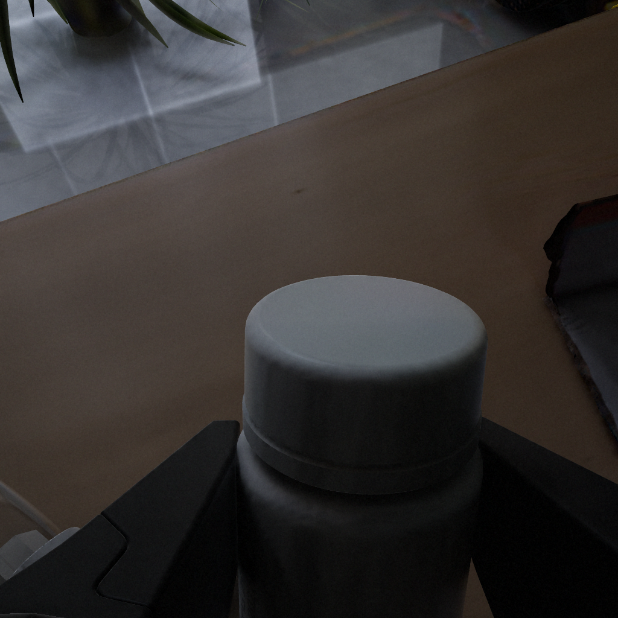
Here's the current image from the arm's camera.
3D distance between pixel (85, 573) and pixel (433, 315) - 0.049 m
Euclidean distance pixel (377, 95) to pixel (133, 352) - 0.174 m
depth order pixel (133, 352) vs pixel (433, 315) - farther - pixel (133, 352)
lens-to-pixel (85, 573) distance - 0.062 m
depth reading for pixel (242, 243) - 0.310 m
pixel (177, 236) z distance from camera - 0.315 m
